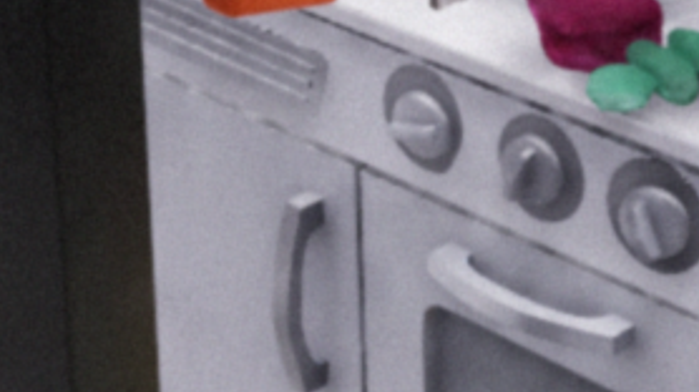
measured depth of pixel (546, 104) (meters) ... 1.22
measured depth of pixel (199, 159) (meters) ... 1.45
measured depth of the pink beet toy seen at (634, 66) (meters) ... 1.20
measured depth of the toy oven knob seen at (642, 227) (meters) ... 1.19
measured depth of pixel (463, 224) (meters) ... 1.30
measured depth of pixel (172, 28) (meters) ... 1.42
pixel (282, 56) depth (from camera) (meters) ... 1.35
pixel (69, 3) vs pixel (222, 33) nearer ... pixel (69, 3)
